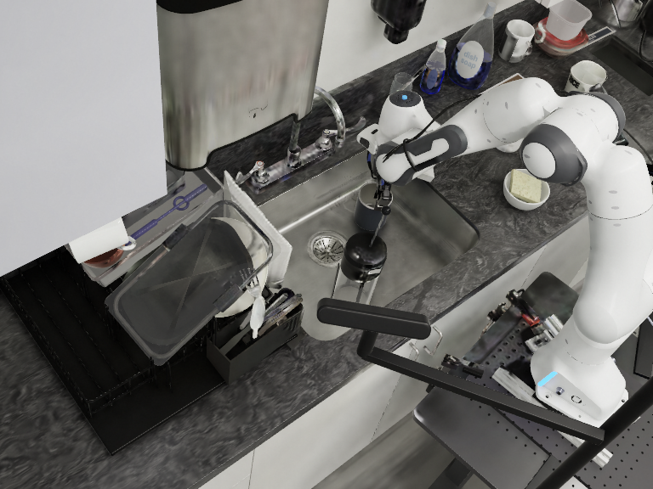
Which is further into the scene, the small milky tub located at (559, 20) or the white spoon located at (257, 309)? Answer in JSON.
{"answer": "small milky tub"}
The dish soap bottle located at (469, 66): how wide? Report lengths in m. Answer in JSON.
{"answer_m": 0.11}
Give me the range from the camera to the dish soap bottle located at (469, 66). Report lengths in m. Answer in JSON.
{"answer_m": 2.13}
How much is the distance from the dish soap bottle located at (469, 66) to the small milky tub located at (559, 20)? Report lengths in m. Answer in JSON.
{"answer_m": 0.35}
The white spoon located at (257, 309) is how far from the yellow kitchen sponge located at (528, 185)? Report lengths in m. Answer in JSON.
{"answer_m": 0.83}
